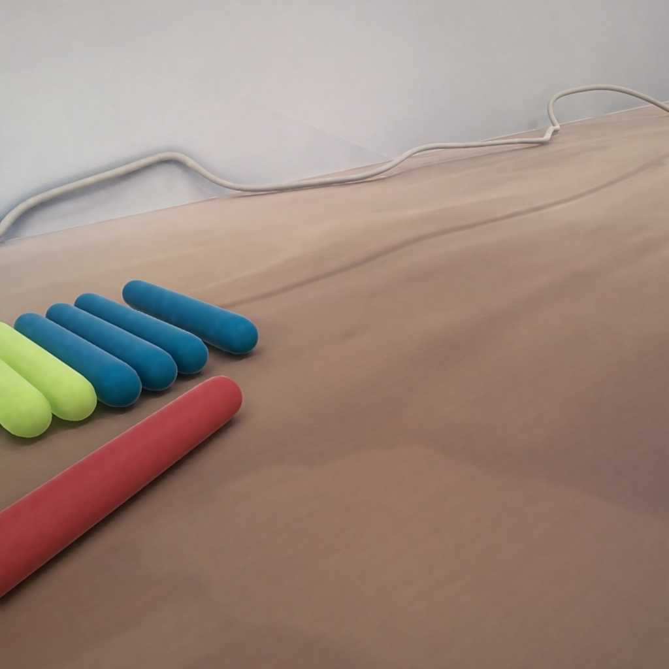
From this vantage point, how far off is the red grip located at (56, 520)?
About 15cm
Check whether the distance from the camera to the white power cord located at (649, 98) exceeds 200cm. Yes or no?
No
distance the red grip located at (56, 520) and the white power cord located at (649, 98)
About 93cm
